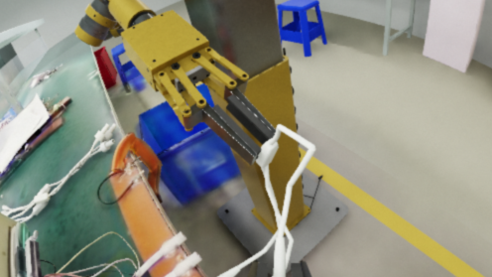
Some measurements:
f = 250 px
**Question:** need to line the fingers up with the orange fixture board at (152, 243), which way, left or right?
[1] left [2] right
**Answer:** 1

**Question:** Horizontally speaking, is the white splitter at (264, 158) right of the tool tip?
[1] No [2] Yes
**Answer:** 1

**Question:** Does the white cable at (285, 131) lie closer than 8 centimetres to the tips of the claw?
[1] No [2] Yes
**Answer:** 1

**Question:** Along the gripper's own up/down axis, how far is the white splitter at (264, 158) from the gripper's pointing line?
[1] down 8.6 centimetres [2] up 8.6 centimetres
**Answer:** 2

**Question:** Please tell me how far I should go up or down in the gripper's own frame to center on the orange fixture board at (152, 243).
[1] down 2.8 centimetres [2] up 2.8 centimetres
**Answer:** 1

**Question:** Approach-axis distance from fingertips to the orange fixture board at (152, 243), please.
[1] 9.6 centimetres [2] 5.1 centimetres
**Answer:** 1

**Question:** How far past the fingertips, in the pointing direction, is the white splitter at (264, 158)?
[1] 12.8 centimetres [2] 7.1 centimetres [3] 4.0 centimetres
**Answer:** 2

